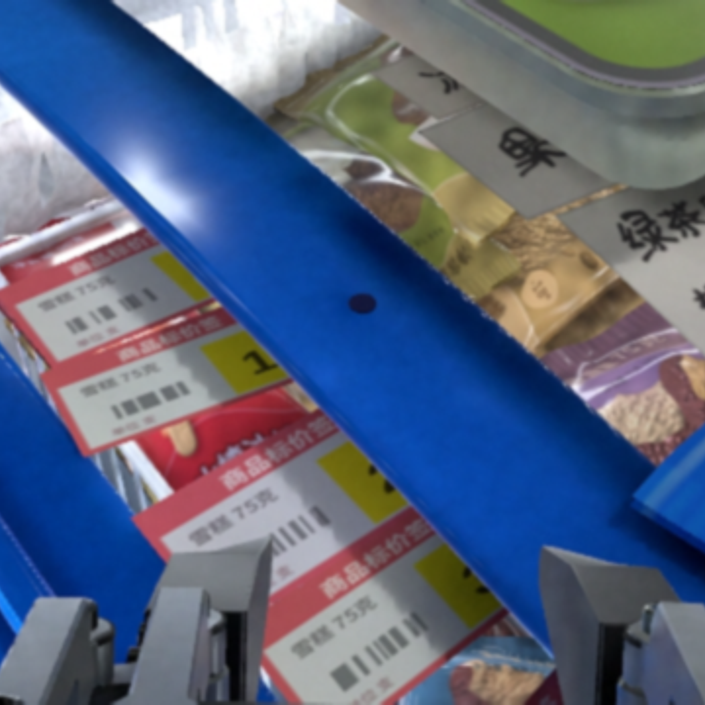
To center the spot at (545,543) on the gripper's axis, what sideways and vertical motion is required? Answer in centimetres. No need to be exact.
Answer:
3 centimetres right; 1 centimetre down.
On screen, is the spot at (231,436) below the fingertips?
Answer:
No.
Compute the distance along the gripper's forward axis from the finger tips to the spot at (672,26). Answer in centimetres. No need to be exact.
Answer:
11 centimetres.
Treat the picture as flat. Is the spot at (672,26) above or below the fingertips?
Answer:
The spot at (672,26) appears above the fingertips in the picture.
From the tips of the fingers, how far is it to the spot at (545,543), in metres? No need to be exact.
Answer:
0.05 metres.
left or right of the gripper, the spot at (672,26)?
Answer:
Right.
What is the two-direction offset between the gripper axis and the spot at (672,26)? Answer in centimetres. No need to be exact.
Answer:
7 centimetres right; 9 centimetres up.
